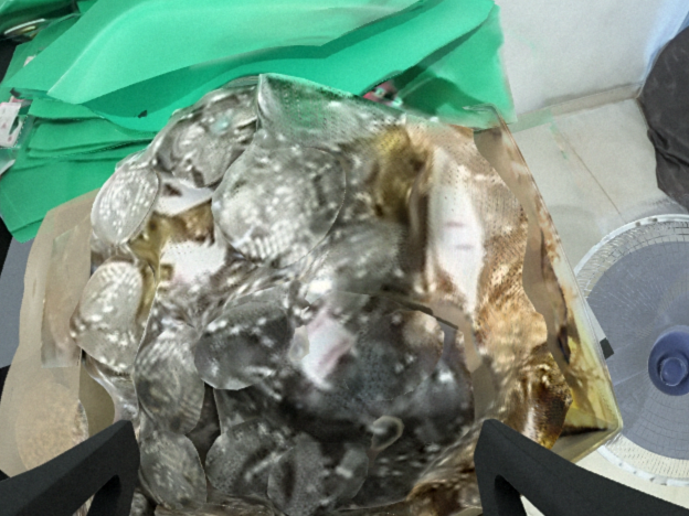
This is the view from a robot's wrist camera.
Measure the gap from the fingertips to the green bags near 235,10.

20.0 cm from the fingertips.

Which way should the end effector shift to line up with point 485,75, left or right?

Right, as far as I can tell.

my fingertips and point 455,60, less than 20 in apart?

Yes

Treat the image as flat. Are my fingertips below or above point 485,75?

The fingertips appear below point 485,75 in the image.

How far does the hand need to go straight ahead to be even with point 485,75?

About 18.5 cm along the axis.

